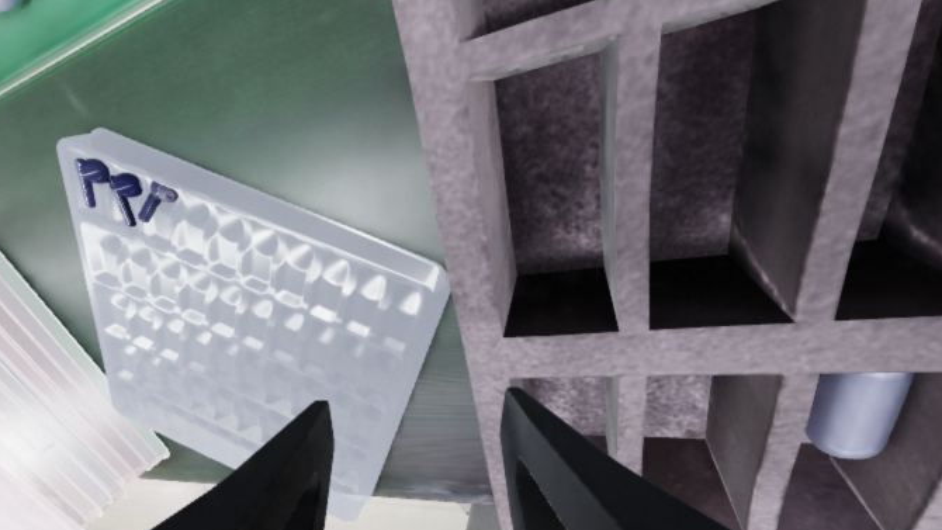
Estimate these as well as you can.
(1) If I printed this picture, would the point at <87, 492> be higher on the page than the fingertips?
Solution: No.
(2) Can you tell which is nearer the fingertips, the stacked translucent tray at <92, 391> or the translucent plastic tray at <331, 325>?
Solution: The translucent plastic tray.
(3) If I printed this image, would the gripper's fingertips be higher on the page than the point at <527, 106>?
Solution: No.
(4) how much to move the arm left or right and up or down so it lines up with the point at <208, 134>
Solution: 12.3 centimeters to the left; 3.6 centimeters up.
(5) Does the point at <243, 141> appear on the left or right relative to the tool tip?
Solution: Left.
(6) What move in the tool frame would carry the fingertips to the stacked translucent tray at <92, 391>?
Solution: 30.6 centimeters to the left; 18.8 centimeters down; 23.0 centimeters forward.
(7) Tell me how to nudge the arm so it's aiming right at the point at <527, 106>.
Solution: 4.8 centimeters to the right; 5.5 centimeters up.
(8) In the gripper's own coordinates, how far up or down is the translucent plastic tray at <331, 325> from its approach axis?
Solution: 6.8 centimeters down.
